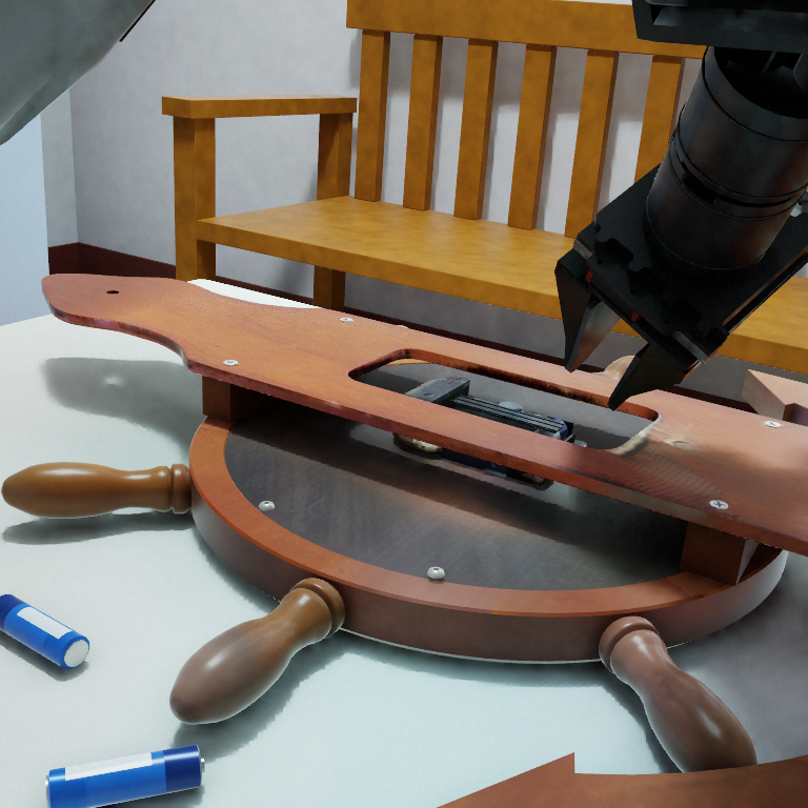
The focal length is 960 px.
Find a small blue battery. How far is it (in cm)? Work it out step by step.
Pixel: (63, 791)
Opposite edges: (120, 757), (128, 800)
Apparent size = √((128 - 120)² + (800 - 757)²) = 44 px
Physical size ≈ 1.4 cm
Distance from the camera = focal length × physical size / apparent size = 960 × 1.4 / 44 = 30.5 cm
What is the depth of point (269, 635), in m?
0.372
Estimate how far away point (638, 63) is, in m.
2.029
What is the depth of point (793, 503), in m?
0.441
